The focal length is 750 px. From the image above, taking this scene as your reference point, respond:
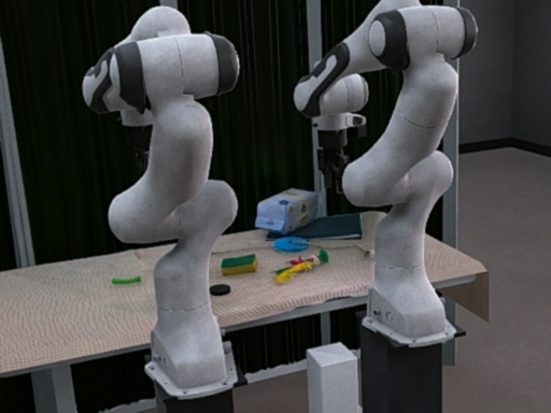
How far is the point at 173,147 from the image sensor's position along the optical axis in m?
1.265

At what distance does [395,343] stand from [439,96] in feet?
1.754

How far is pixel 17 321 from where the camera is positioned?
1.856 meters

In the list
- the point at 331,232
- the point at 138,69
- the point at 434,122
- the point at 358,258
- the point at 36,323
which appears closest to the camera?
the point at 138,69

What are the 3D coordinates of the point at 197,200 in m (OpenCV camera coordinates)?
(-0.152, -0.012, 1.463)

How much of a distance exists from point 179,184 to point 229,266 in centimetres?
76.0

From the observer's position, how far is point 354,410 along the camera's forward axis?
1.533 meters

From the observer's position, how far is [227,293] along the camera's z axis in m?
1.943

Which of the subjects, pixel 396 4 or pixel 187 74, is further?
pixel 396 4

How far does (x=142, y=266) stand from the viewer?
217.8 cm

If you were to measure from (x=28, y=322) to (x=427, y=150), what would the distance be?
104.8cm

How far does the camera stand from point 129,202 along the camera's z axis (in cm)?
142.4

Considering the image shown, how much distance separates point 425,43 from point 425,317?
1.905ft

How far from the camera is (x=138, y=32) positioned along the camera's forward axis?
132.5cm

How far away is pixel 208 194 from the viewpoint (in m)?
1.473

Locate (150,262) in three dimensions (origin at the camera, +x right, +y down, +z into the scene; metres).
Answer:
(-0.369, 0.166, 2.211)

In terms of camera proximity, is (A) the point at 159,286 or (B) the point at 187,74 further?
(A) the point at 159,286
